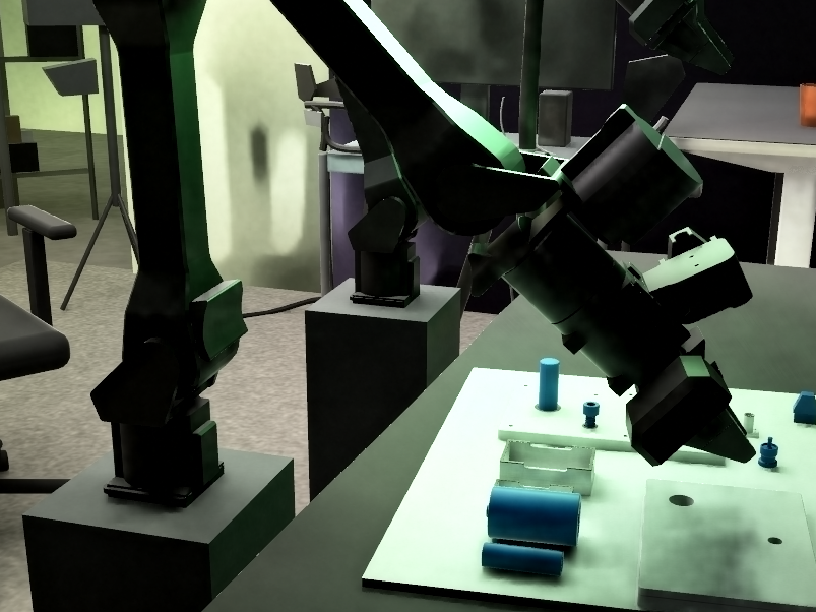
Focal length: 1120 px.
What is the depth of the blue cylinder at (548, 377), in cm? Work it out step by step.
Real size: about 4.3 cm
Edges: (547, 410), (549, 358)
Size in the image = sqrt((549 - 547)^2 + (410 - 358)^2) = 52 px
Distance from the camera = focal length * real size / size in the image = 1120 * 4.3 / 52 = 92.6 cm
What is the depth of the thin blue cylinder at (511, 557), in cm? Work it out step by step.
Real size: about 5.0 cm
Edges: (481, 554), (562, 563)
Size in the image = sqrt((562 - 481)^2 + (563 - 554)^2) = 81 px
Distance from the camera = focal length * real size / size in the image = 1120 * 5.0 / 81 = 69.1 cm
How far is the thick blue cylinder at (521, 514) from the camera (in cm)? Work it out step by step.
Real size: about 6.0 cm
Edges: (485, 511), (580, 520)
Size in the image = sqrt((580 - 485)^2 + (520 - 511)^2) = 95 px
Distance from the camera = focal length * real size / size in the image = 1120 * 6.0 / 95 = 70.7 cm
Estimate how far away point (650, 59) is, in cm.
235.0
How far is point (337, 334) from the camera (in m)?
1.227
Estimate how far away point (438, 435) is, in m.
0.889
